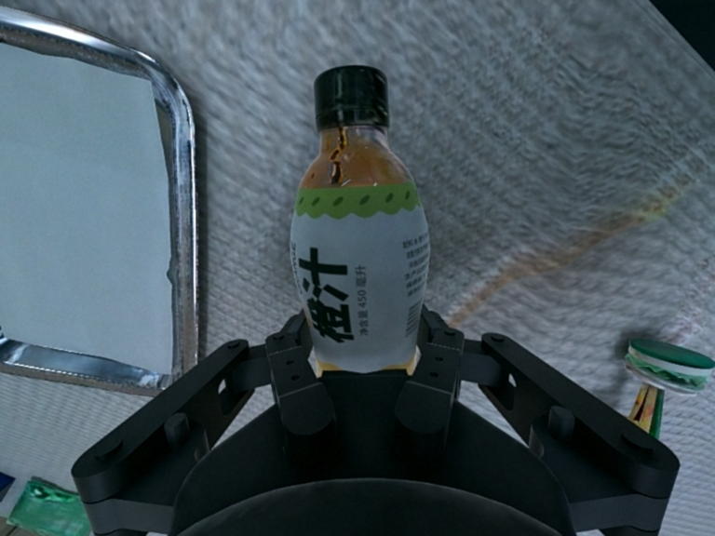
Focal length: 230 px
need to line up on the metal tray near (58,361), how much each way
In mm, please.
263 to the left, then 57 down
How far forward of the tool tip is the metal tray, along the tool axis? In mm, please. Leave out the unit.
34
